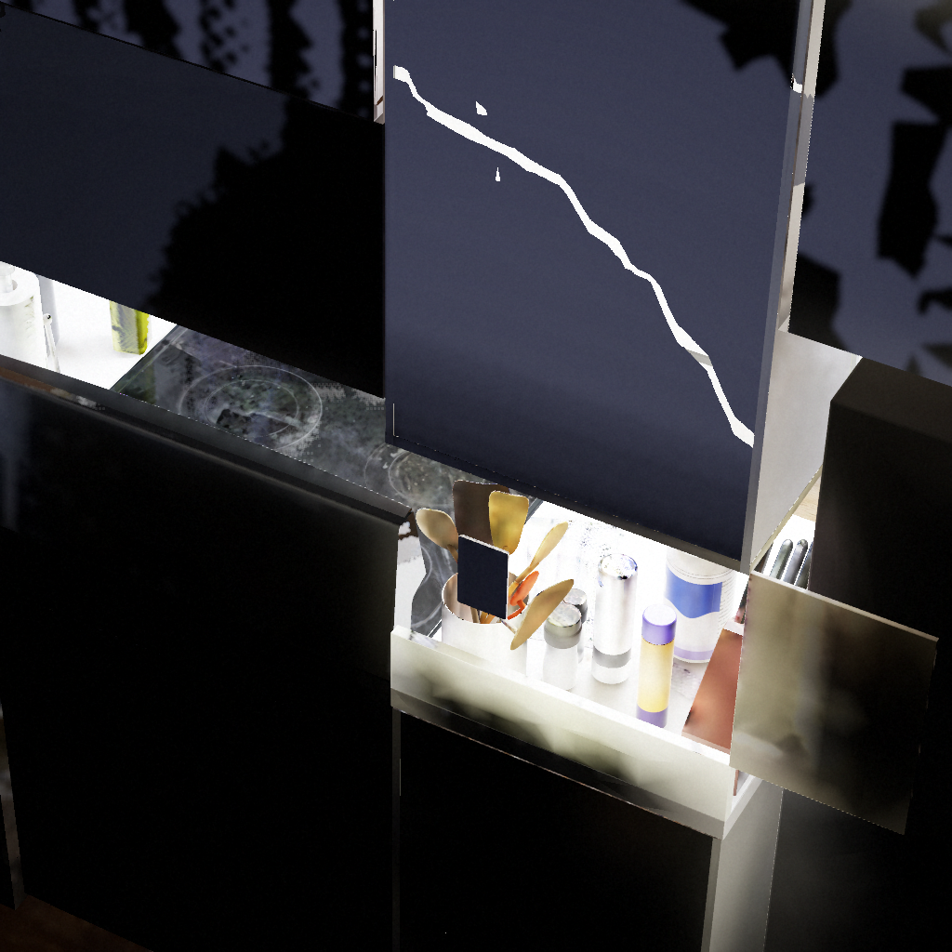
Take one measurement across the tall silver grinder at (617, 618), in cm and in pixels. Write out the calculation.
Physical size ≈ 5.8 cm
Opposite edges: (594, 617), (633, 619)
Apparent size = √((633 − 594)² + (619 − 617)²) = 39 px
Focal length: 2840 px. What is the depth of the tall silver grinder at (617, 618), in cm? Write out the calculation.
Depth = focal length × physical size / apparent size = 2840 × 5.8 / 39 = 422.4 cm
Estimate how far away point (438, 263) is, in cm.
363.0
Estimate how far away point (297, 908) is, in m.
4.64
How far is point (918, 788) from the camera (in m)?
3.78
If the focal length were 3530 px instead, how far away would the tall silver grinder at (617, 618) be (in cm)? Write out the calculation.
Depth = focal length × physical size / apparent size = 3530 × 5.8 / 39 = 525.0 cm
